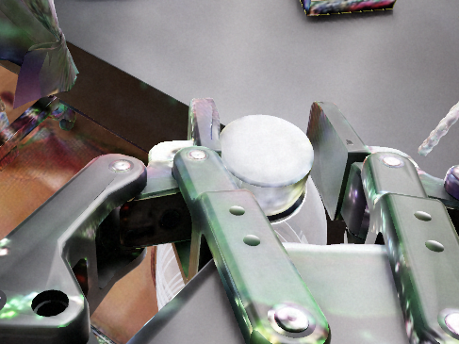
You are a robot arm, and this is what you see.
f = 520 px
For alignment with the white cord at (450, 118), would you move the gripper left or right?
right
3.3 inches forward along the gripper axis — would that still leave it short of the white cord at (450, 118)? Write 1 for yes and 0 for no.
0
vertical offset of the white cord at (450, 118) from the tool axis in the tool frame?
down by 0.7 inches
